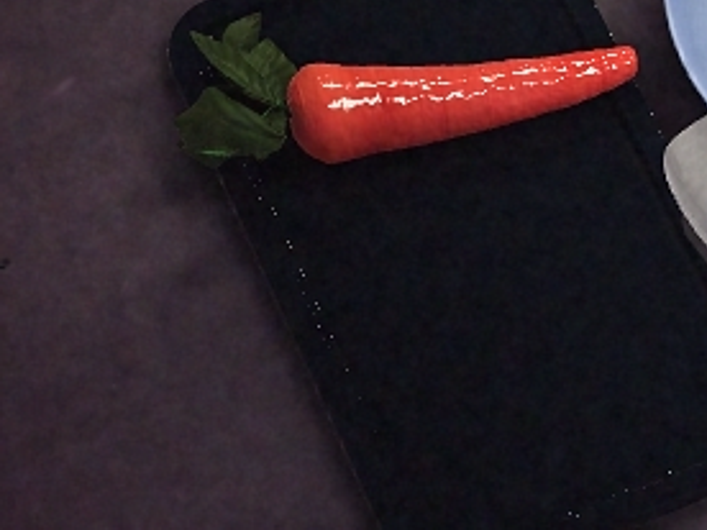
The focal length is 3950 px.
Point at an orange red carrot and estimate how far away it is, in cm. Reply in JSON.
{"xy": [388, 96], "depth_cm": 150.4}
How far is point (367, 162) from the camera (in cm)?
152.7
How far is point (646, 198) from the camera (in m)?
1.524
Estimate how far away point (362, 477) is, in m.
1.460
